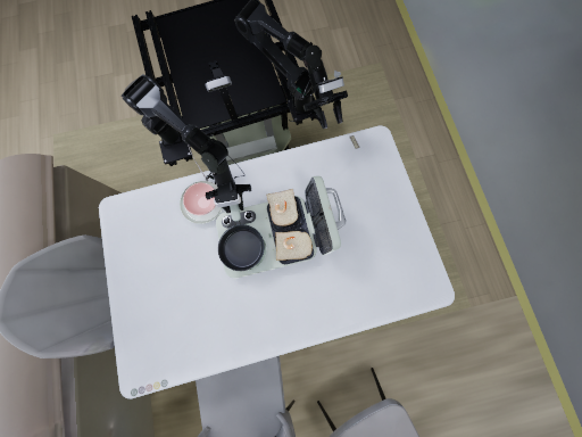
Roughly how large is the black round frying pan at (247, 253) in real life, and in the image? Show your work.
True size: about 16.3 cm
Opposite edges: (230, 268), (251, 226)
Size in the image = sqrt((251 - 230)^2 + (268 - 226)^2) = 47 px
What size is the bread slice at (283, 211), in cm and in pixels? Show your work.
True size: about 13.2 cm
Opposite edges: (279, 191), (286, 225)
Size in the image = sqrt((286 - 279)^2 + (225 - 191)^2) = 35 px
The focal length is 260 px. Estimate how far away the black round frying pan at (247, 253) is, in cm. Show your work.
Distance from the camera = focal length * true size / size in the image = 260 * 16.3 / 47 = 90.2 cm
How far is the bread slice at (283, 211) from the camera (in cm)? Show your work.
Distance from the camera = focal length * true size / size in the image = 260 * 13.2 / 35 = 98.1 cm
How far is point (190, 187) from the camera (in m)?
1.03
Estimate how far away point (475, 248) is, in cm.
175.5
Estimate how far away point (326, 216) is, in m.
0.81
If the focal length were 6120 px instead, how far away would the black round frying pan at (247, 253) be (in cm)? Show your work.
Distance from the camera = focal length * true size / size in the image = 6120 * 16.3 / 47 = 2122.5 cm
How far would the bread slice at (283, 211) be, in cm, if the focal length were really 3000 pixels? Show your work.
Distance from the camera = focal length * true size / size in the image = 3000 * 13.2 / 35 = 1131.4 cm
